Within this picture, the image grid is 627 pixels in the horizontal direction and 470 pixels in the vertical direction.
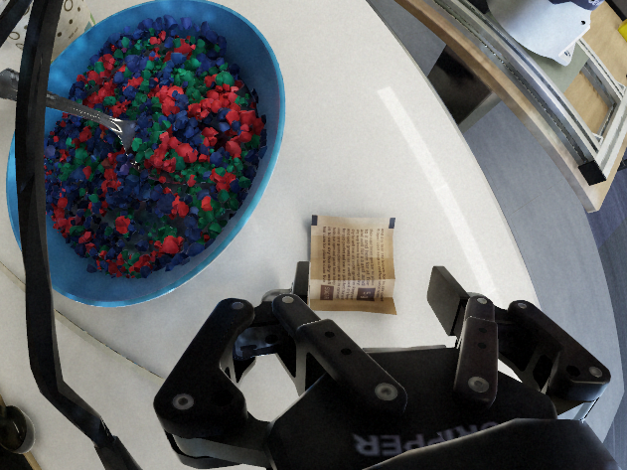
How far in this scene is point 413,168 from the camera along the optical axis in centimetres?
19.9

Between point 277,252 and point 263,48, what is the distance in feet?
0.385

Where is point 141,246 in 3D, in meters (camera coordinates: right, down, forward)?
(-0.090, 0.007, 0.146)

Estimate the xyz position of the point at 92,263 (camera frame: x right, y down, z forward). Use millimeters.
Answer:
(-127, 17, 148)

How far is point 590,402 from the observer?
0.063 meters

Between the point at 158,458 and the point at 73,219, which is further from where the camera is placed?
the point at 158,458

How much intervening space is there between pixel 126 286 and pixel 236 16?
0.151 metres

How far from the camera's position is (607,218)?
113.8 cm

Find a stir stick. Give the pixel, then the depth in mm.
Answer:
[110, 354], 175 mm

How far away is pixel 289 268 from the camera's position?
7.44 inches

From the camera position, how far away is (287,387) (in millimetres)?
181

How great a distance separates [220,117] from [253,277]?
0.095 metres

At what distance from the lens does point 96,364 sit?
0.175 metres

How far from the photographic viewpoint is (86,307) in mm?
179

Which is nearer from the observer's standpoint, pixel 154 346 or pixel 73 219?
pixel 73 219

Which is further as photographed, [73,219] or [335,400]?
[73,219]

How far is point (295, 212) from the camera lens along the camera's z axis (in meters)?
0.193

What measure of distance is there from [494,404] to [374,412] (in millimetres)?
35

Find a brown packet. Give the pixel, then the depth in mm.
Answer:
[341, 258], 184 mm
